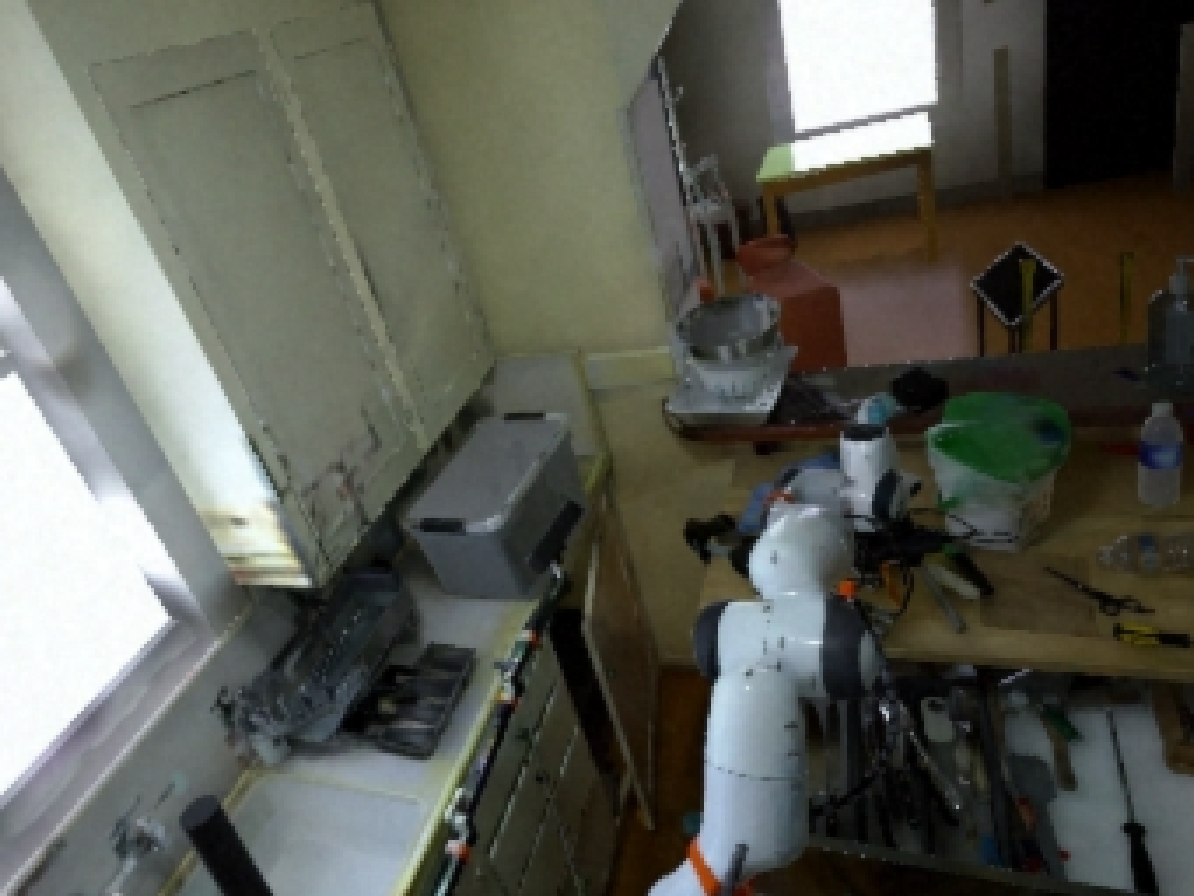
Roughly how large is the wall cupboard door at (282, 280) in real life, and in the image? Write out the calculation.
Physical size ≈ 95.8 cm
Edges: (169, 49), (388, 496)
Apparent size = √((388 − 169)² + (496 − 49)²) = 498 px
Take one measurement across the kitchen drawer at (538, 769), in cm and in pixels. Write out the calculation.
Physical size ≈ 45.4 cm
Edges: (498, 881), (567, 694)
Apparent size = √((567 − 498)² + (881 − 694)²) = 199 px
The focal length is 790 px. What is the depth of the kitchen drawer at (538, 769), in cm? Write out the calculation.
Depth = focal length × physical size / apparent size = 790 × 45.4 / 199 = 180.2 cm
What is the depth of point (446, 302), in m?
2.058
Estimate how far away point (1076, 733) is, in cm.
135.8
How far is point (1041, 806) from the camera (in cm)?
128.5
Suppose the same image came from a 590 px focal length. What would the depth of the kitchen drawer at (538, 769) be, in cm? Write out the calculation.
Depth = focal length × physical size / apparent size = 590 × 45.4 / 199 = 134.6 cm
